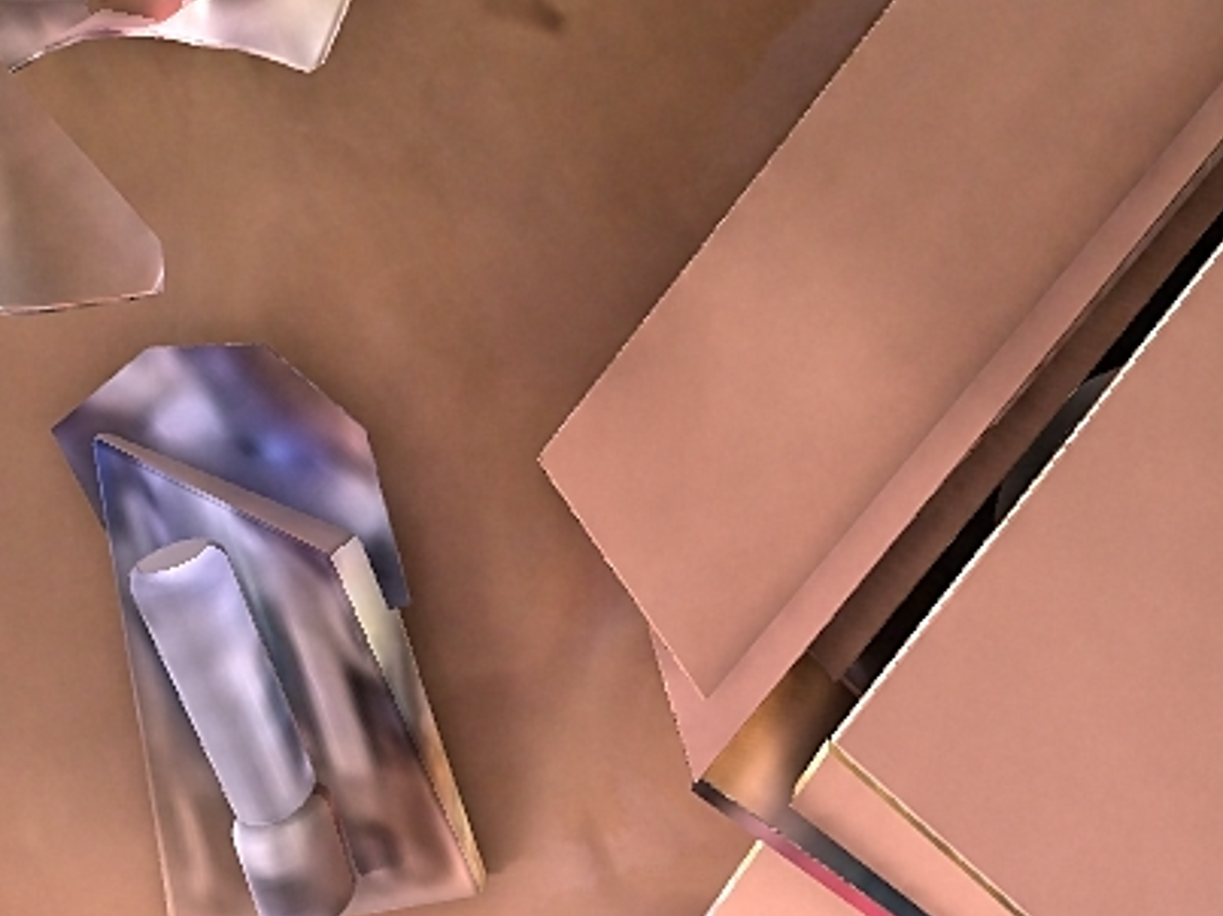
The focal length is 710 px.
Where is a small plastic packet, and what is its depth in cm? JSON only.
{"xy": [262, 823], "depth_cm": 19.1}
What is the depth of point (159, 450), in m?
0.194
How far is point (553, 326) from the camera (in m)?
0.213
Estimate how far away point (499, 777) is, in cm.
22.6
